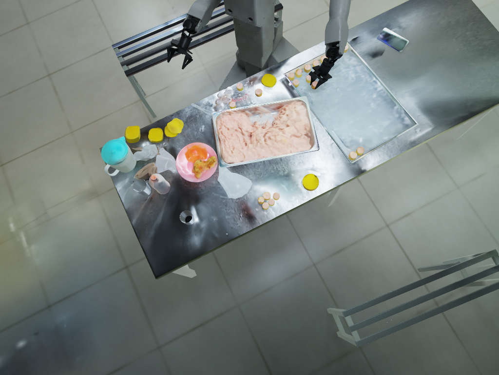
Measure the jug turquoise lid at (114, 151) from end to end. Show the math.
Real size ≈ 14.0 cm
Edge pixels: (101, 156), (128, 147)
Size in the image = √((128 − 101)² + (156 − 147)²) = 28 px
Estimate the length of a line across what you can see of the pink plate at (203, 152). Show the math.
Real size ≈ 22.3 cm
Edge pixels: (196, 142), (196, 182)
Size in the image = 182 − 142 = 40 px
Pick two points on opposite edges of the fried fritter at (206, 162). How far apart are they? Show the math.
Real size ≈ 14.5 cm
Edge pixels: (193, 172), (215, 156)
Size in the image = √((215 − 193)² + (172 − 156)²) = 27 px
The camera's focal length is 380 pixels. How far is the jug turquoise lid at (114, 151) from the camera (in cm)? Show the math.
Depth = focal length × real size / size in the image = 380 × 14.0 / 28 = 190.0 cm
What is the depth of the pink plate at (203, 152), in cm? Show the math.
Depth = focal length × real size / size in the image = 380 × 22.3 / 40 = 211.8 cm
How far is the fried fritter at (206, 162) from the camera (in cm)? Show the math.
Depth = focal length × real size / size in the image = 380 × 14.5 / 27 = 204.1 cm
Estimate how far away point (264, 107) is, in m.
2.088
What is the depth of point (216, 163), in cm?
202.3
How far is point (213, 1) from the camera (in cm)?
207.1
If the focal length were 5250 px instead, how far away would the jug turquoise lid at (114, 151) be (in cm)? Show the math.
Depth = focal length × real size / size in the image = 5250 × 14.0 / 28 = 2625.0 cm
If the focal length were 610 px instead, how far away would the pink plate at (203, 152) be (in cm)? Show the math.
Depth = focal length × real size / size in the image = 610 × 22.3 / 40 = 340.1 cm
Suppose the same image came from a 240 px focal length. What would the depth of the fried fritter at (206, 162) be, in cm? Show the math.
Depth = focal length × real size / size in the image = 240 × 14.5 / 27 = 128.9 cm
